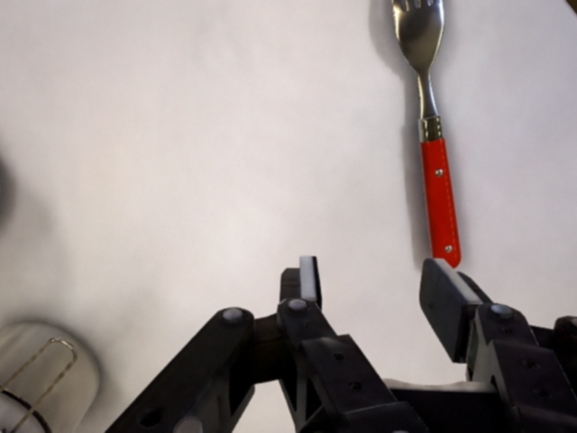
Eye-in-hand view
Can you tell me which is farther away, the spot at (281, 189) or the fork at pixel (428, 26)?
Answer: the spot at (281, 189)
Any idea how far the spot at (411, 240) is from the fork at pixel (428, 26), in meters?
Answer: 0.129 m
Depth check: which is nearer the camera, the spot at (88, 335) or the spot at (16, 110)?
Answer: the spot at (16, 110)
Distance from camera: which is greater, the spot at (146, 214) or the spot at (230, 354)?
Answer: the spot at (146, 214)
